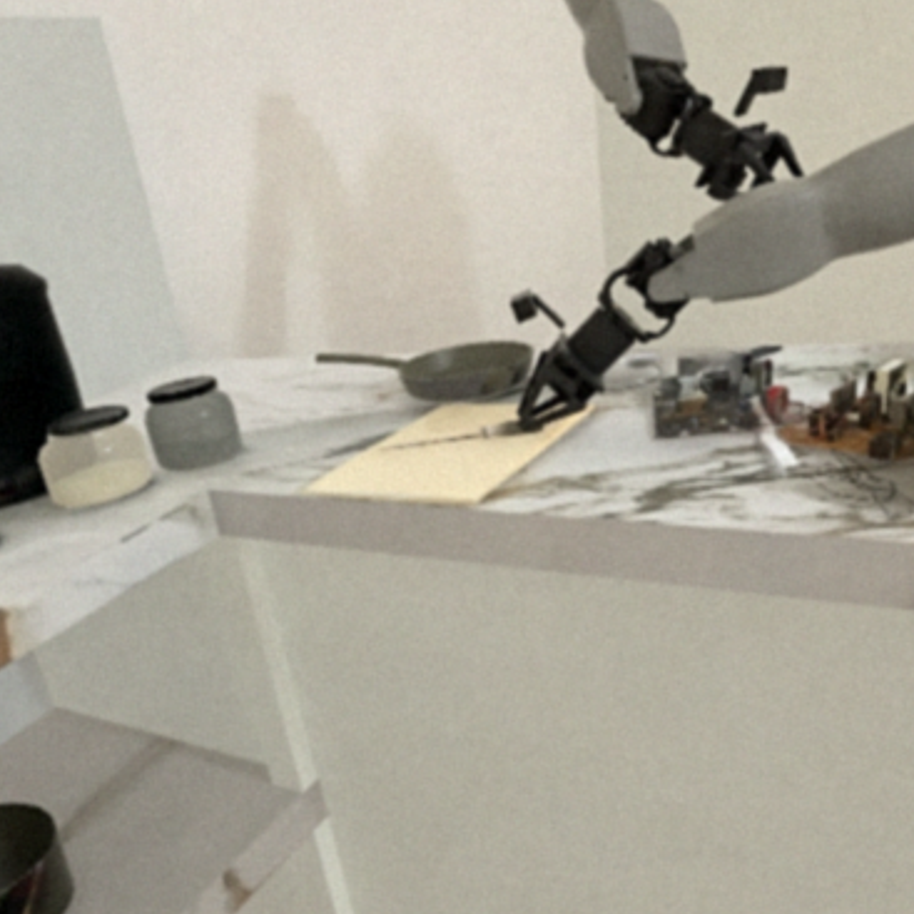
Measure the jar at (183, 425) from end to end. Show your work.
Real size ≈ 11.1 cm
Endpoints: (149, 434), (235, 413)
Size in the image = sqrt((235 - 149)^2 + (434 - 413)^2) = 89 px
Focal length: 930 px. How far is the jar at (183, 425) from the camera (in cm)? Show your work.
Distance from the camera = focal length * real size / size in the image = 930 * 11.1 / 89 = 116.0 cm
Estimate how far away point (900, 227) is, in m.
0.891
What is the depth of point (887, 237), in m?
0.903
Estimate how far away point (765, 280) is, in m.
0.941
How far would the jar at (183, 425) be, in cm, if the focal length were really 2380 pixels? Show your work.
Distance from the camera = focal length * real size / size in the image = 2380 * 11.1 / 89 = 296.8 cm
